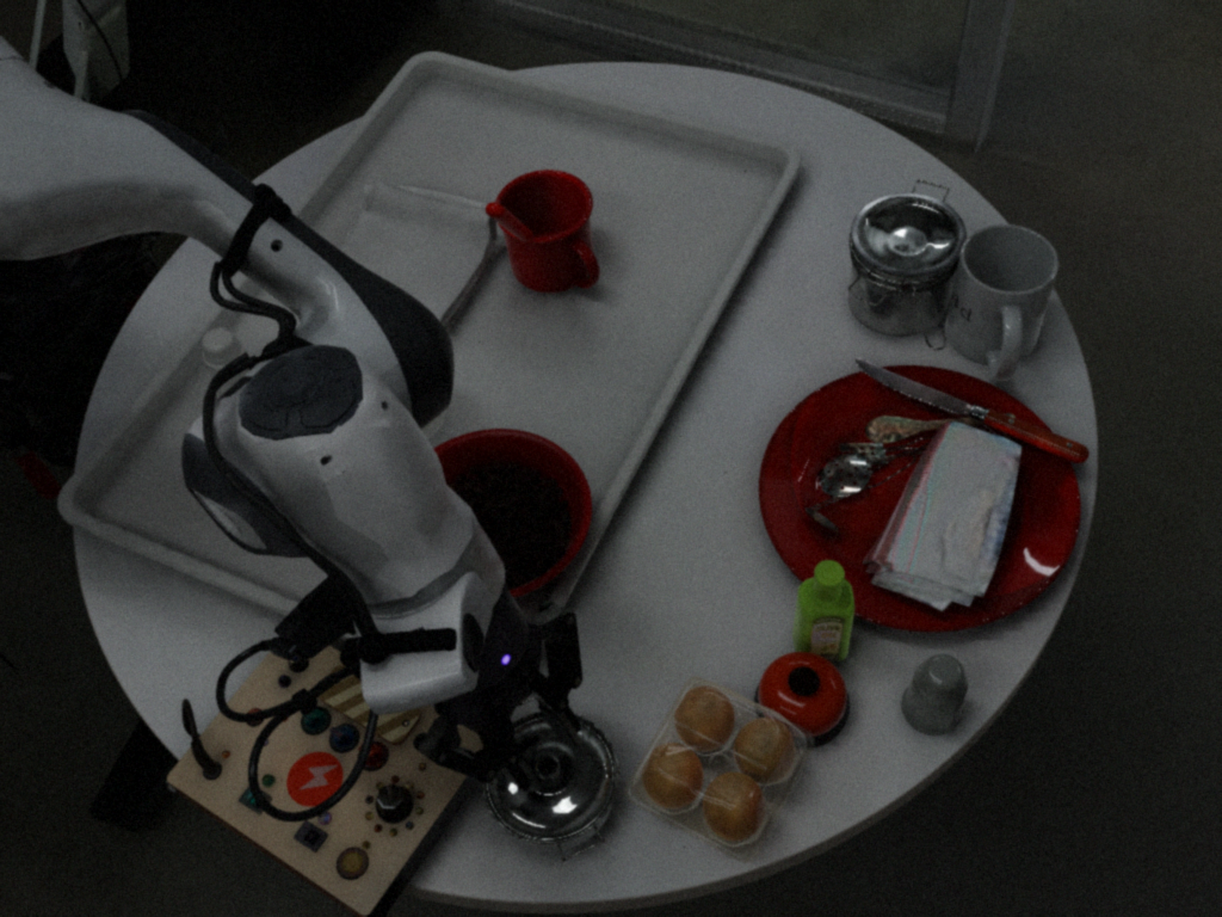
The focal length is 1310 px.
Between the mug at pixel x=992, y=284 and the green bottle at pixel x=818, y=609, the greater distance from the camera belongs to the mug.
The physical length of the mug at pixel x=992, y=284 comes to roughly 12 cm.
The knife appears at a camera distance of 108 cm.
The red mug at pixel x=561, y=217 has a depth from the camera of 127 cm.
Side to side, the width of the mug at pixel x=992, y=284 is about 8 cm.
